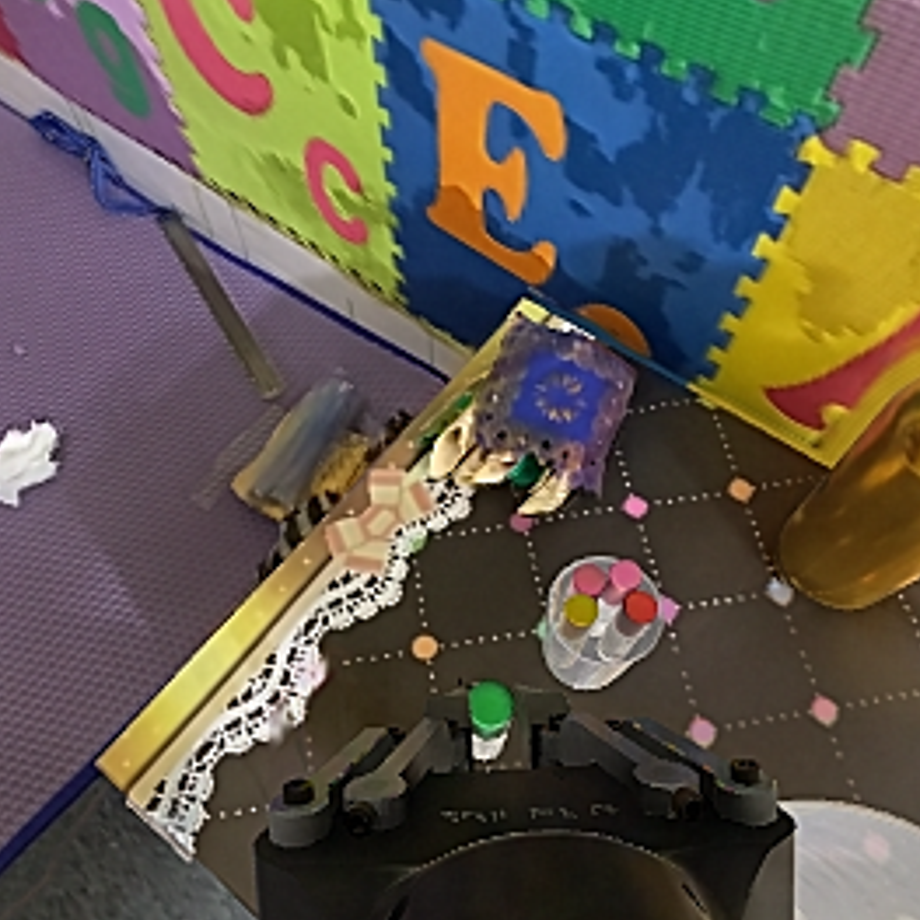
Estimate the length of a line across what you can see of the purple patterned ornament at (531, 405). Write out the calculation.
True size: about 11.1 cm
Opposite edges: (501, 482), (562, 328)
Apparent size = sqrt((562 - 501)^2 + (482 - 328)^2) = 166 px
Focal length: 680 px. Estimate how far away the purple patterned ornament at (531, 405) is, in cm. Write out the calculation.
Depth = focal length * true size / apparent size = 680 * 11.1 / 166 = 45.5 cm
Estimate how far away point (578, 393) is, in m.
0.44
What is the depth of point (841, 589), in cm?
38.2
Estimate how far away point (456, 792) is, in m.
0.13
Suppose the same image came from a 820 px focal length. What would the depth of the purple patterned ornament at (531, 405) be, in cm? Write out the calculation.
Depth = focal length * true size / apparent size = 820 * 11.1 / 166 = 54.8 cm
